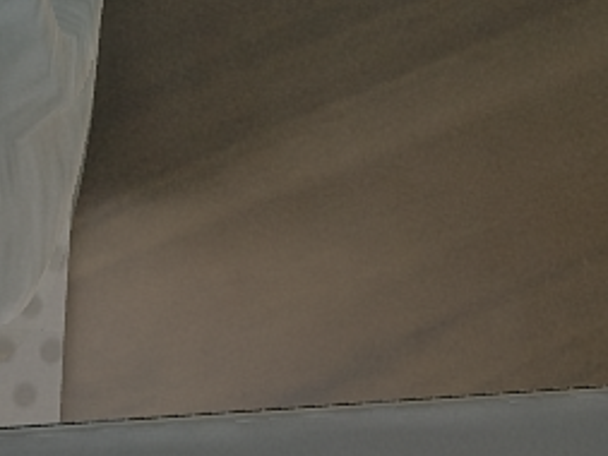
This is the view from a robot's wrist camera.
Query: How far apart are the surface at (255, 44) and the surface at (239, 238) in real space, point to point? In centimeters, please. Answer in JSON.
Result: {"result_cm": 3.7}
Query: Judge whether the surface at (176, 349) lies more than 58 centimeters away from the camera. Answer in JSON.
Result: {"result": false}
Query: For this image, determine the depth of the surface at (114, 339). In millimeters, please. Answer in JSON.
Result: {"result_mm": 236}
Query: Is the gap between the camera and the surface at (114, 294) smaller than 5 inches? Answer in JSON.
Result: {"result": false}
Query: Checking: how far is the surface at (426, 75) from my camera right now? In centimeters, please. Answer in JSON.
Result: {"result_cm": 23.6}
